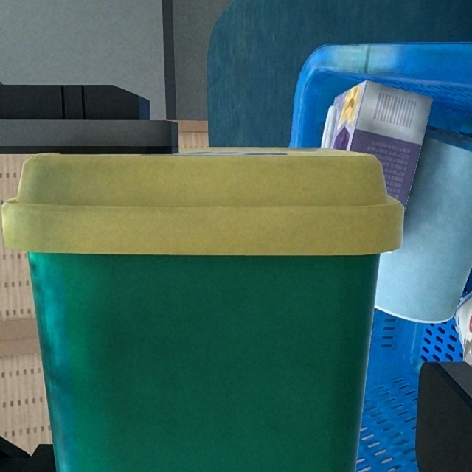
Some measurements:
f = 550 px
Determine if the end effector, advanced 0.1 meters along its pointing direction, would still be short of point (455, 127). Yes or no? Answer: Yes
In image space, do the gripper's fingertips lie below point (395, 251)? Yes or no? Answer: Yes
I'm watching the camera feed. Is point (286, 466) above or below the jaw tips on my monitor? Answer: Below
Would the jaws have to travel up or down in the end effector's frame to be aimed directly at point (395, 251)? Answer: Down
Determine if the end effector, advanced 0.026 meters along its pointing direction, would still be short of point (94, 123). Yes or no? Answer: No
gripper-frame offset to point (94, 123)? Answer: 0.022 meters left, 0.052 meters up, 0.012 meters forward
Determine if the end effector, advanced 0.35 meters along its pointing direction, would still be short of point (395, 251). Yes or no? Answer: No
